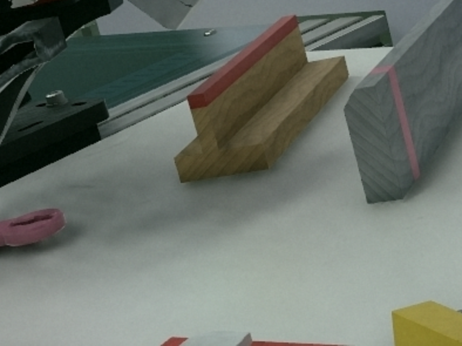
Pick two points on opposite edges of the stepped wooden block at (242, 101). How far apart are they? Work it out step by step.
True size ≈ 4.6 cm
Edges: (212, 75), (290, 143)
Size in pixels = √((290 - 212)² + (143 - 75)²) = 103 px
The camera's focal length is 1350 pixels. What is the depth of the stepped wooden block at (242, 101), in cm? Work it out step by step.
Distance = focal length · true size / size in pixels = 1350 · 4.6 / 103 = 60.3 cm
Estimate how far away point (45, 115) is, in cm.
73.5
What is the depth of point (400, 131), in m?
0.501
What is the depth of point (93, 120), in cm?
72.7
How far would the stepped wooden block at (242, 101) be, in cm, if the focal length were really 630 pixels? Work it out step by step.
Distance = focal length · true size / size in pixels = 630 · 4.6 / 103 = 28.1 cm
